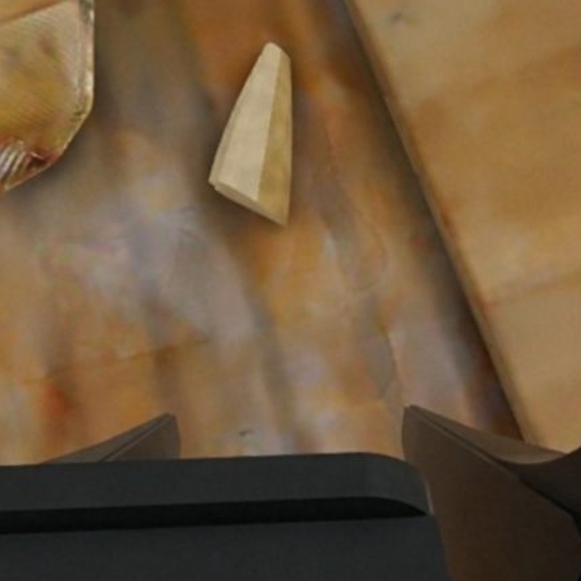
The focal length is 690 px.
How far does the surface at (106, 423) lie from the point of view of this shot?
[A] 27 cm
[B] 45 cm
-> [A] 27 cm
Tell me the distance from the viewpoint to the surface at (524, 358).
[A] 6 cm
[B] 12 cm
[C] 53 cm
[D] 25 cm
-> [D] 25 cm
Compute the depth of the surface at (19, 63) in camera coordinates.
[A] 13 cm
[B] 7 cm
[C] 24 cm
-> [C] 24 cm
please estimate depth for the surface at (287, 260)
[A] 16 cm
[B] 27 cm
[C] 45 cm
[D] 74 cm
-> [B] 27 cm
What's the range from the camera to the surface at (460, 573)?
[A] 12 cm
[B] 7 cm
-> [A] 12 cm
